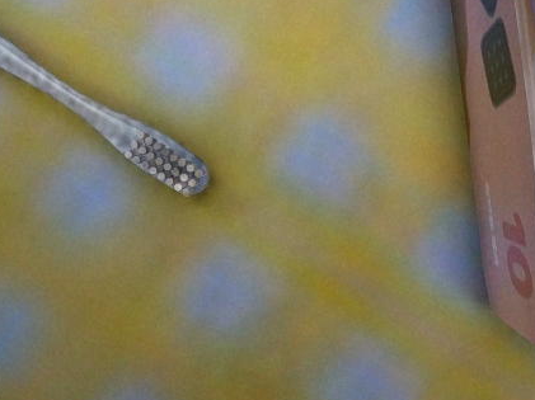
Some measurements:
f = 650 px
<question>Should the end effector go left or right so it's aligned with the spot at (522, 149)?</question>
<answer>Right</answer>
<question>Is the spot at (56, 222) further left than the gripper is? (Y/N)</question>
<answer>Y</answer>
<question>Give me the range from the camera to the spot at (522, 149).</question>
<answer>Roughly 16.2 centimeters</answer>
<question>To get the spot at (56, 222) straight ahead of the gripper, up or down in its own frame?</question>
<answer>Down</answer>
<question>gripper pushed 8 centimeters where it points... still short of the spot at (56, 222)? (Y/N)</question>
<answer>Y</answer>
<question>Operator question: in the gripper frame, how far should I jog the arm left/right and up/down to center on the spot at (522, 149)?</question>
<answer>Right by 5.3 centimeters, down by 2.1 centimeters</answer>
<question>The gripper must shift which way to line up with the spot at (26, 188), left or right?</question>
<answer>Left</answer>
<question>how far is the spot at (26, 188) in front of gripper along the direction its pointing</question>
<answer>Roughly 12.9 centimeters</answer>
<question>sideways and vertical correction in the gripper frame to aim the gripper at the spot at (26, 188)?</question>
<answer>Left by 8.9 centimeters, down by 5.3 centimeters</answer>
